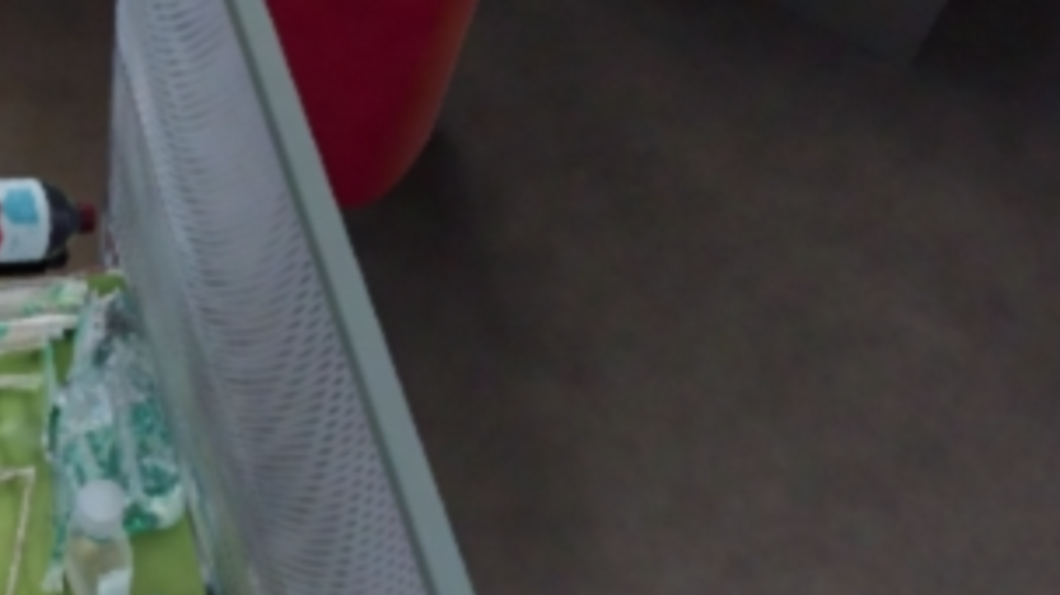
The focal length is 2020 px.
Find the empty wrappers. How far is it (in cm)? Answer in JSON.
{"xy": [117, 432], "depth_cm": 179.3}
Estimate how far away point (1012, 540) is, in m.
2.946
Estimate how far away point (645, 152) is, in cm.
317.6
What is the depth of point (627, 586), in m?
2.784
